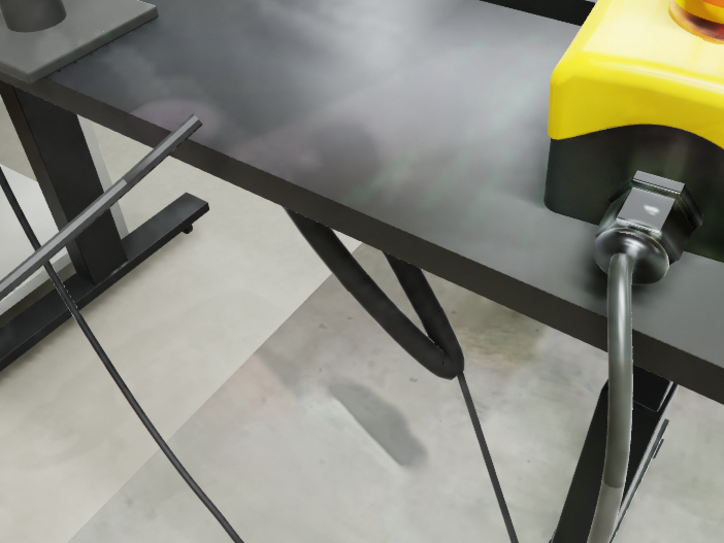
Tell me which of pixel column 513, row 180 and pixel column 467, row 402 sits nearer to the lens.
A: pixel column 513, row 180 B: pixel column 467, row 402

A

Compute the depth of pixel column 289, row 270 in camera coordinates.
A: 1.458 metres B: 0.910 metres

A

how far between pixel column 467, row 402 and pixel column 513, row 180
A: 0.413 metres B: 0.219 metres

B

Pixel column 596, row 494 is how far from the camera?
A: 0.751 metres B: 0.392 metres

A

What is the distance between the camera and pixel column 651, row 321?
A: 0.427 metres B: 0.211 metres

B

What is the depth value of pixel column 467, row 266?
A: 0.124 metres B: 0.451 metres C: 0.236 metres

C

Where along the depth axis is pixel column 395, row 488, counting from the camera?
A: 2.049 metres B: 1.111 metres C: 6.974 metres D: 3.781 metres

B

